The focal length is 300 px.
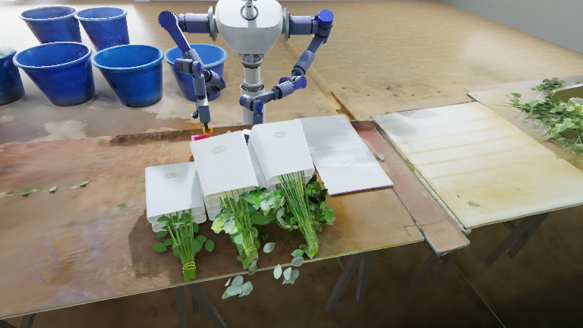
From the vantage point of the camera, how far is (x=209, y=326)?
1.615 metres

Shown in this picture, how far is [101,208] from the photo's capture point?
3.999ft

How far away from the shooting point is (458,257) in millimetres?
2116

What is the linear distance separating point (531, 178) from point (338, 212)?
1020 millimetres

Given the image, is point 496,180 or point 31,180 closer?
point 31,180

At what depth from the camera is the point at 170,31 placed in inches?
58.08

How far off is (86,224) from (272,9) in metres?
1.274

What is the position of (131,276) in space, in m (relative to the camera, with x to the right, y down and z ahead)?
(-0.537, 0.379, 1.009)

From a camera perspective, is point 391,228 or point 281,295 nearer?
point 391,228

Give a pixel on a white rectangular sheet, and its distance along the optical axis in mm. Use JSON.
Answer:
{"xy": [344, 143], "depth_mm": 1619}

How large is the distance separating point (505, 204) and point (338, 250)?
0.827 meters

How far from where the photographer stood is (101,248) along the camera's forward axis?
1.082 m

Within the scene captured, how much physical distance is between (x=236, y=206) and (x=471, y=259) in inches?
71.54

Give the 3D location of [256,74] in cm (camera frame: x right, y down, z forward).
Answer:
(-22.1, -56.4, 188.1)

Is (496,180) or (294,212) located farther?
(496,180)

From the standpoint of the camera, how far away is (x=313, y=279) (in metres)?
1.851

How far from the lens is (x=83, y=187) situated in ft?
4.267

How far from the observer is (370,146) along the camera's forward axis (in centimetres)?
164.0
